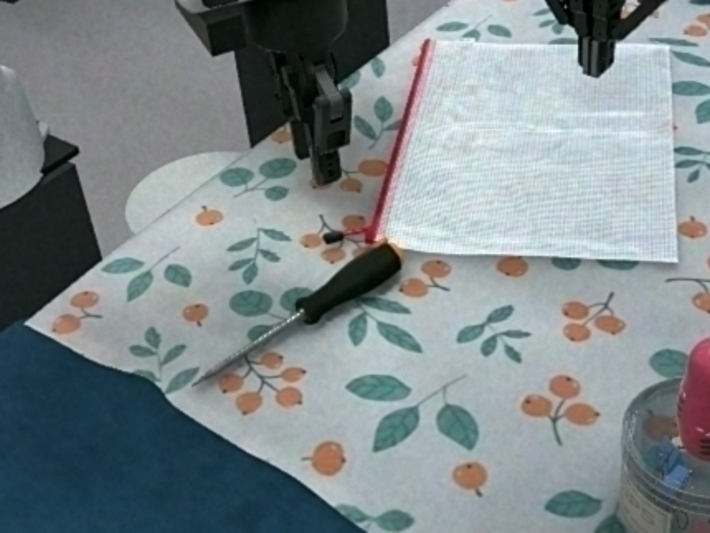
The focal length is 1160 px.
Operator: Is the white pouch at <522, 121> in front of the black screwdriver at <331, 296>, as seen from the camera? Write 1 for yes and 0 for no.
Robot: 0
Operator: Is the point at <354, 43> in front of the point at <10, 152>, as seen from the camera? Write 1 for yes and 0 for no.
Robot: 0
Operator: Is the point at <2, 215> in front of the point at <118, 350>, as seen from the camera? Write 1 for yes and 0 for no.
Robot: 0
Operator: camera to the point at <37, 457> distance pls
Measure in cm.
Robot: 82.1
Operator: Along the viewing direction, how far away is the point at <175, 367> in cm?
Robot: 87.6
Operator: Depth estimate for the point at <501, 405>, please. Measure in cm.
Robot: 81.9
